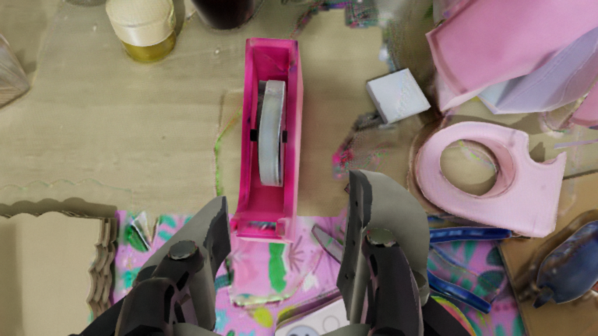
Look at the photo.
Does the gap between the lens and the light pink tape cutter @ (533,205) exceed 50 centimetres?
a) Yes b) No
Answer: b
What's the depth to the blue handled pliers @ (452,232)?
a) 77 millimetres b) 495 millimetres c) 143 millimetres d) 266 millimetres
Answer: d
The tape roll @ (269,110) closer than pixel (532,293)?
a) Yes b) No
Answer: a
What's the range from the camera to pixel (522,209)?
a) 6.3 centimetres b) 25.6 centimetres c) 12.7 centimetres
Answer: b
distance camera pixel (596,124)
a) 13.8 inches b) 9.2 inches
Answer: b
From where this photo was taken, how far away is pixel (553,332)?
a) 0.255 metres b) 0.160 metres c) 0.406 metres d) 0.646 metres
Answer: a
